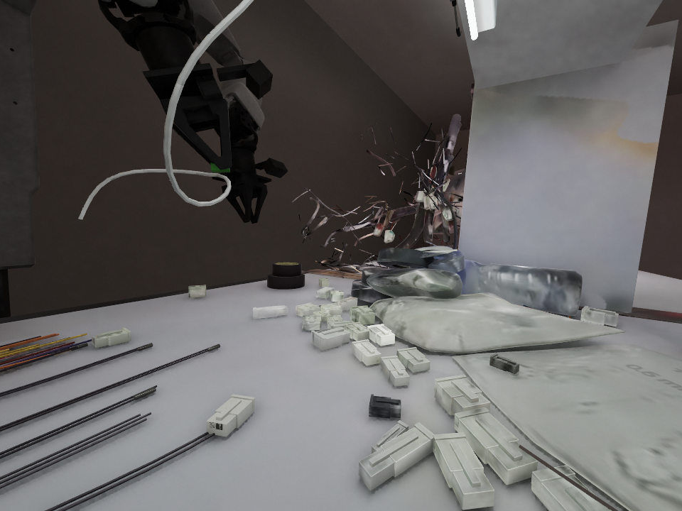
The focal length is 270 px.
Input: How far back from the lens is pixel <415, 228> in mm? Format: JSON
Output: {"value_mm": 546}
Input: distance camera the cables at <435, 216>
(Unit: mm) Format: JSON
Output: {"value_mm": 691}
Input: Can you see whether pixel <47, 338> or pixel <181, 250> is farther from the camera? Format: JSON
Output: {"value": "pixel <181, 250>"}
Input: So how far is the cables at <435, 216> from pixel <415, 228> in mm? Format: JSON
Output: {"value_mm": 185}
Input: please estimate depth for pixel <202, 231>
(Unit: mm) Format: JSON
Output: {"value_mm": 2166}
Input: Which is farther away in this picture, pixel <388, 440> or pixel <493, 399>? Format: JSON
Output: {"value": "pixel <493, 399>"}
